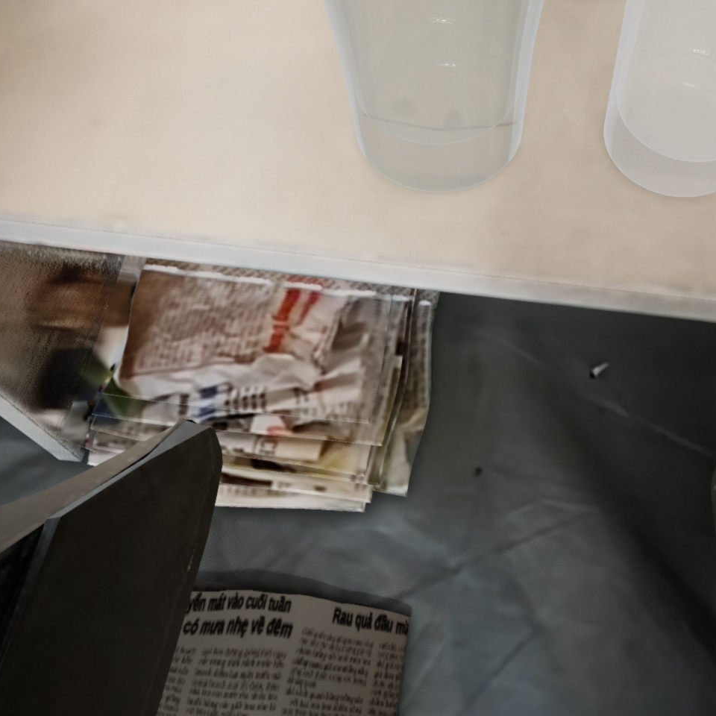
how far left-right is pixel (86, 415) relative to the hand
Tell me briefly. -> That's 22.0 centimeters to the left.
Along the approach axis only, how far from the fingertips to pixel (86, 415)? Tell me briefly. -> 20.0 centimeters more.
